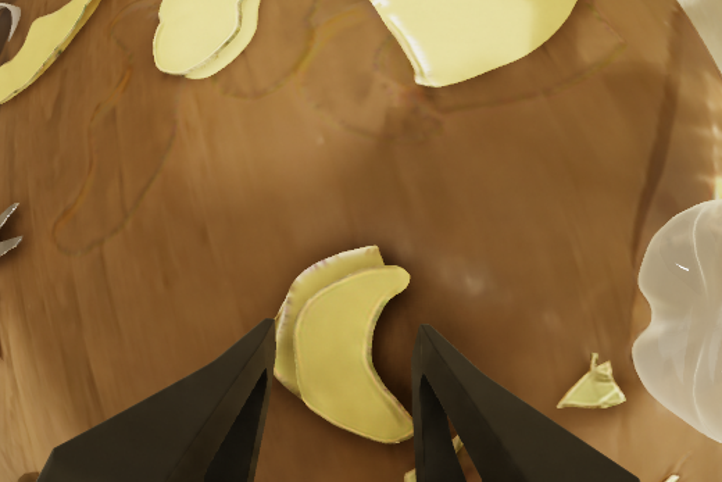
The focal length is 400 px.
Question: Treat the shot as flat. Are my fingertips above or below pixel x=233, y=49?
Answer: below

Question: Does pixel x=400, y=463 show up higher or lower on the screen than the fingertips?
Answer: lower

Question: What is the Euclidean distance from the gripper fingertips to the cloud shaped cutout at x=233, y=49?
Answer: 0.133 m

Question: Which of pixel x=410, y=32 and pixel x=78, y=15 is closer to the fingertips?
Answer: pixel x=410, y=32

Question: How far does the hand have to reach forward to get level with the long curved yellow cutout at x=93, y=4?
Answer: 0.141 m

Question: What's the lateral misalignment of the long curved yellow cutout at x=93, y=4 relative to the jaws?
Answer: 0.159 m left

